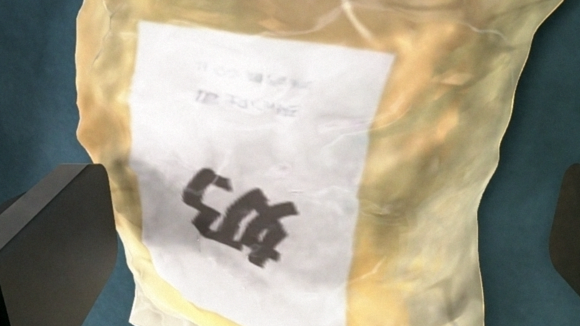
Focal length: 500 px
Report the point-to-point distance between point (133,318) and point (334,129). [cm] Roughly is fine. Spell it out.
Eleven centimetres.

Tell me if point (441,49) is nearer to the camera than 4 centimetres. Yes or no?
No.

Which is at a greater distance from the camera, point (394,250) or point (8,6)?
Point (8,6).

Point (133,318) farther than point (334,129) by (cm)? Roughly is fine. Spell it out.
Seven centimetres.

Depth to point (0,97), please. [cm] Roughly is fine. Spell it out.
Sixteen centimetres.

